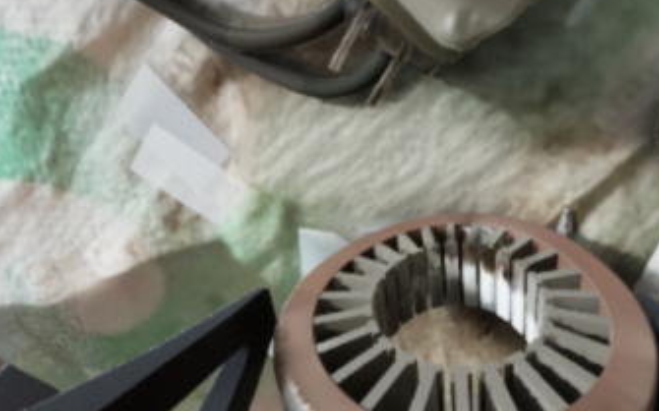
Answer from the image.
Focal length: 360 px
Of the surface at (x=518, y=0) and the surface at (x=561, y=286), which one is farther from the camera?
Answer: Of the surface at (x=561, y=286) and the surface at (x=518, y=0), the one sitting further away is the surface at (x=561, y=286).
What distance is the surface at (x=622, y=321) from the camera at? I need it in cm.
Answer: The z-distance from the camera to the surface at (x=622, y=321) is 7.3 centimeters.
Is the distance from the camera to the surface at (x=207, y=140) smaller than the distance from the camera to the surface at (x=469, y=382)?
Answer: no
